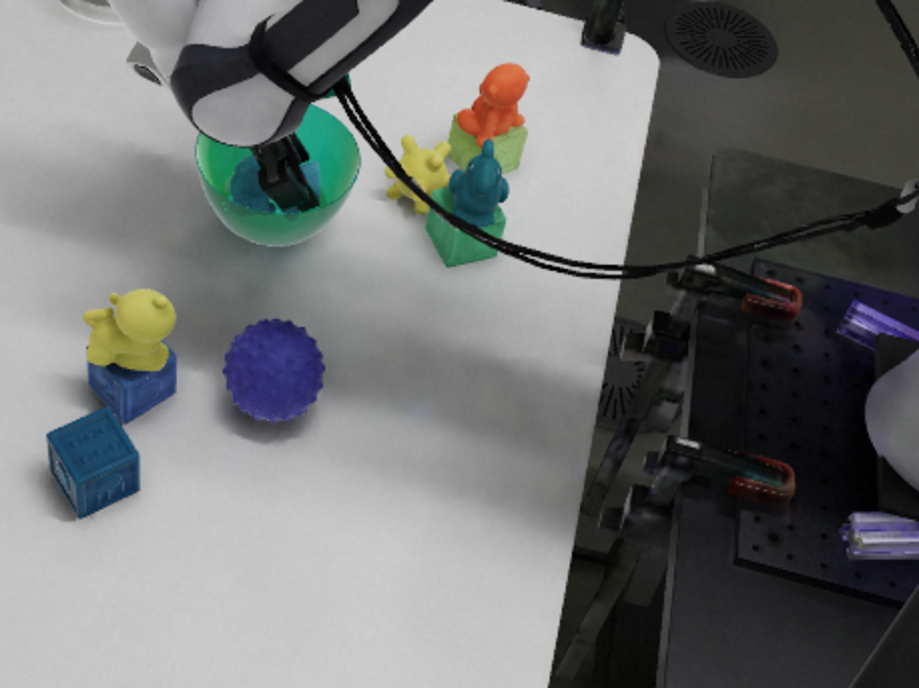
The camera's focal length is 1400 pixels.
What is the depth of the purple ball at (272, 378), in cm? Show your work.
True size ≈ 8.4 cm
Edge pixels: (268, 420), (279, 319)
Size in the image = √((279 - 268)² + (420 - 319)²) = 102 px
Depth = focal length × true size / size in the image = 1400 × 8.4 / 102 = 115.3 cm
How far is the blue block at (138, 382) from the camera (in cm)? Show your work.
True size ≈ 7.2 cm
Edge pixels: (96, 394), (176, 373)
Size in the image = √((176 - 96)² + (394 - 373)²) = 83 px
Depth = focal length × true size / size in the image = 1400 × 7.2 / 83 = 121.4 cm
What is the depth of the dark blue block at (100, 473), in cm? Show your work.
True size ≈ 7.4 cm
Edge pixels: (74, 421), (115, 503)
Size in the image = √((115 - 74)² + (503 - 421)²) = 92 px
Depth = focal length × true size / size in the image = 1400 × 7.4 / 92 = 112.6 cm
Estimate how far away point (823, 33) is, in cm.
267.6
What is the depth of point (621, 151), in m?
1.46
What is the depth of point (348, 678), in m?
1.04
